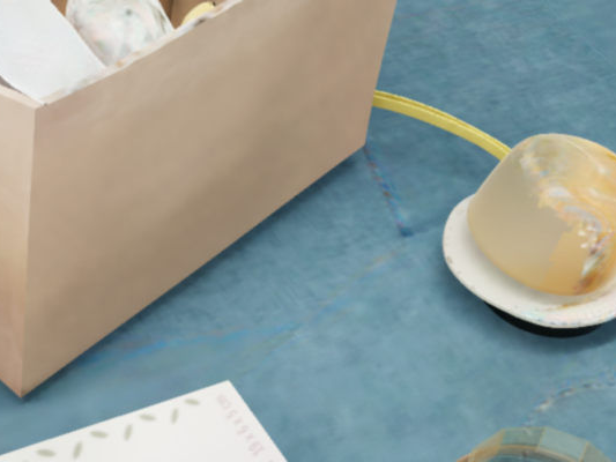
| estimated 3D distance, the jelly cup at x=550, y=231 to the yellow tape measure at x=447, y=120 | 4.3 inches |
| the yellow tape measure at x=447, y=120 depth estimate | 31.0 inches |
| range the spot at pixel x=51, y=92 to the spot at pixel x=163, y=111 | 2.2 inches |
| the jelly cup at x=550, y=231 camera depth | 27.5 inches |
| the spot at pixel x=163, y=111 camera depth | 23.9 inches |
| the spot at pixel x=54, y=239 distance from lens | 23.7 inches |
